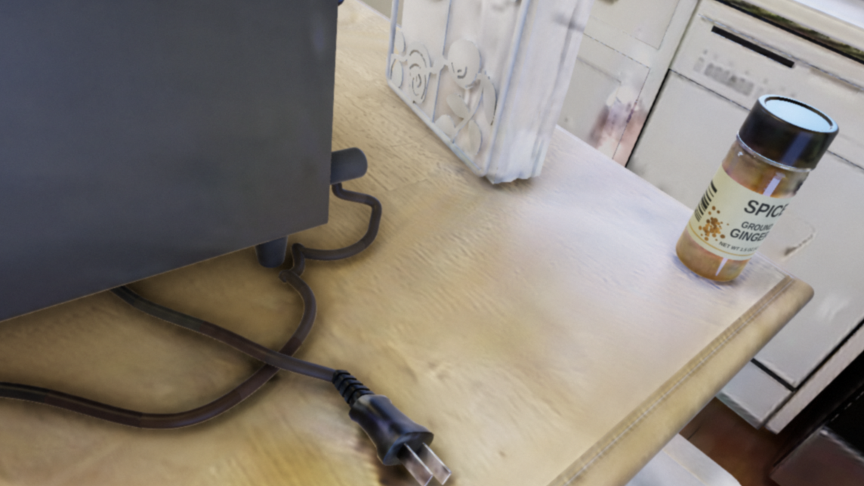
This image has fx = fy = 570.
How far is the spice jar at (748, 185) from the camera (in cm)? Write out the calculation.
True span ~ 4.4 cm
Edge pixels: (719, 166), (785, 209)
Apparent span = sqrt((785 - 719)**2 + (209 - 166)**2) = 79 px
Depth = focal length * true span / apparent span = 570 * 4.4 / 79 = 31.7 cm
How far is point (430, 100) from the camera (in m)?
0.427
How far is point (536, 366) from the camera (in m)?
0.282
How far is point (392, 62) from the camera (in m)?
0.457
